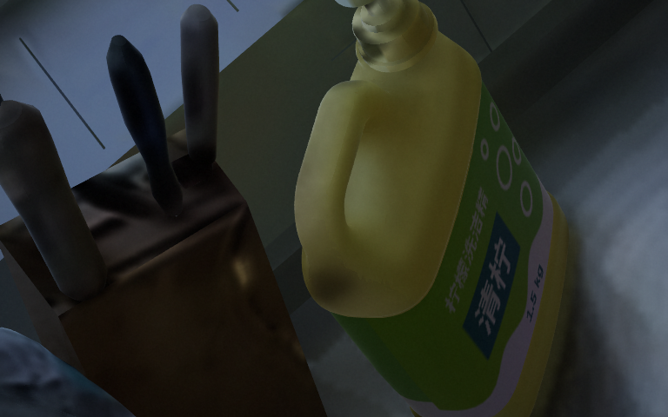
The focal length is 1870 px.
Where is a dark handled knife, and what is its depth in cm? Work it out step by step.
Pixel: (144, 122)
Edge pixels: (128, 131), (164, 119)
Size in the image = √((164 − 128)² + (131 − 119)²) = 38 px
Real size ≈ 1.8 cm
Depth = focal length × real size / size in the image = 1870 × 1.8 / 38 = 88.6 cm
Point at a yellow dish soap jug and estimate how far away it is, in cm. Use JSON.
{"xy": [460, 284], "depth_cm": 89.6}
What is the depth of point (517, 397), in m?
0.96
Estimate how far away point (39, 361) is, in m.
0.90
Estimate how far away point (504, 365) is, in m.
0.95
